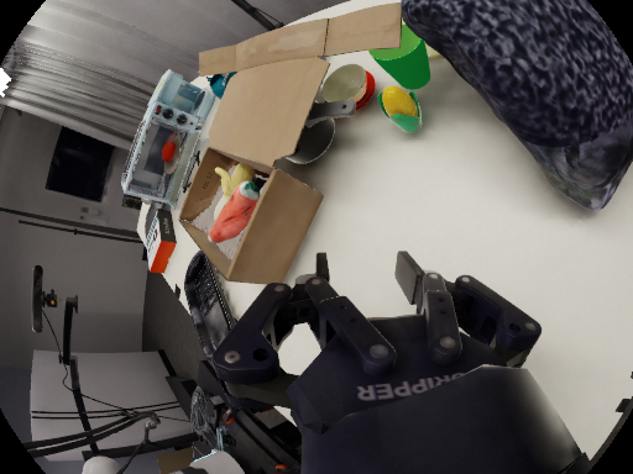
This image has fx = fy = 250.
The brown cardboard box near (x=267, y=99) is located 276 millimeters from the end effector's fingertips.
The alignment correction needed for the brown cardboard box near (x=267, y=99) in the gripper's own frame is 99 millimeters to the left and 152 millimeters up.
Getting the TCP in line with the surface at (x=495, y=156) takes 180 millimeters to the right and 86 millimeters up.
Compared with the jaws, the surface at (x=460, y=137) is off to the right.
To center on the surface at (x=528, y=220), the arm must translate right.
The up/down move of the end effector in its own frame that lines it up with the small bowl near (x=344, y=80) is 199 millimeters up.
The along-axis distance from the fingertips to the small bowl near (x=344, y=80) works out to 275 millimeters.
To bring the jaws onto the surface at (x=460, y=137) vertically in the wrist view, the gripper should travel 104 millimeters up.
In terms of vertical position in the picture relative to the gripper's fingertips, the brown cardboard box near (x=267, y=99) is further up.
